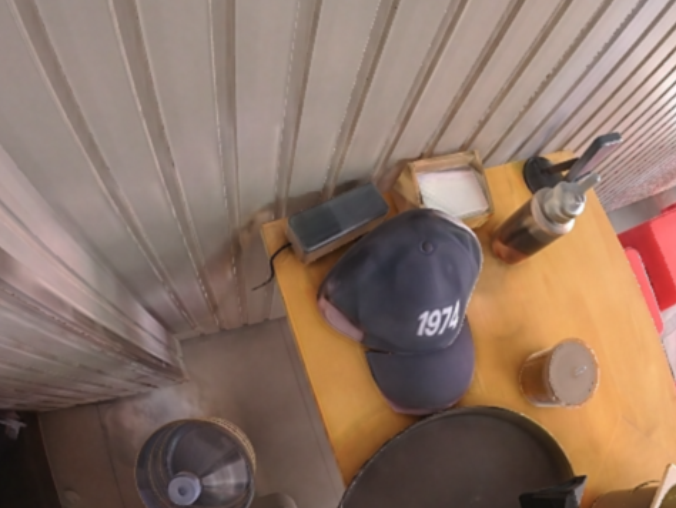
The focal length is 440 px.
sensor-to-dark grey box seen at (311, 231) distance - 53 cm
the pump bottle seen at (531, 219) depth from viewpoint - 52 cm
the dark blue cap seen at (367, 290) to the pump bottle seen at (531, 219) dist - 23 cm
the spot at (341, 310) depth (from camera) - 52 cm
